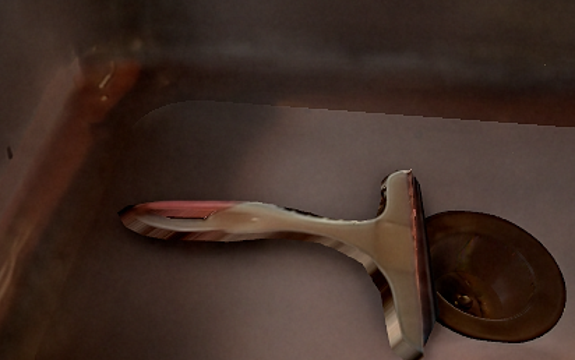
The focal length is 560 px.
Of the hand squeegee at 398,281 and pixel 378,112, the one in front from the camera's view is the hand squeegee at 398,281.
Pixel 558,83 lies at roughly 38.1 centimeters from the camera.
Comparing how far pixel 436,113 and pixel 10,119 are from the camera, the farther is pixel 436,113.
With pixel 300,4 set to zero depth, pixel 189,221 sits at -7.2 centimeters.
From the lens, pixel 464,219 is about 33.4 centimeters away.
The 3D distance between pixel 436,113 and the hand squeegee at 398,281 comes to 13.9 centimeters.
